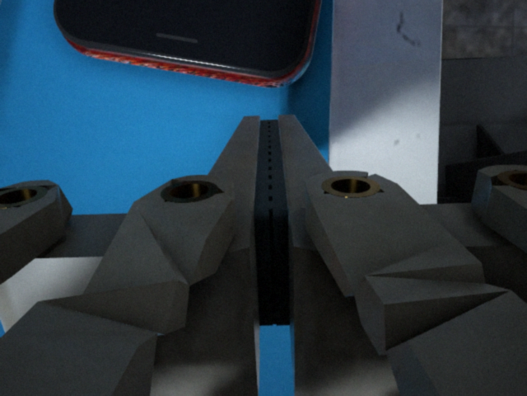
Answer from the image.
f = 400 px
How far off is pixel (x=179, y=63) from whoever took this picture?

11.5 centimeters

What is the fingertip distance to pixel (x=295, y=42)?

3.5 centimeters

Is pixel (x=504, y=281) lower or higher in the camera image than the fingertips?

lower

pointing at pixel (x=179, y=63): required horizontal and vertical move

2.6 centimeters left / 2.1 centimeters up

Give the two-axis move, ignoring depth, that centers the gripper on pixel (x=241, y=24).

0.8 centimeters left / 3.1 centimeters up

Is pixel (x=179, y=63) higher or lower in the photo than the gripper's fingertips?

higher

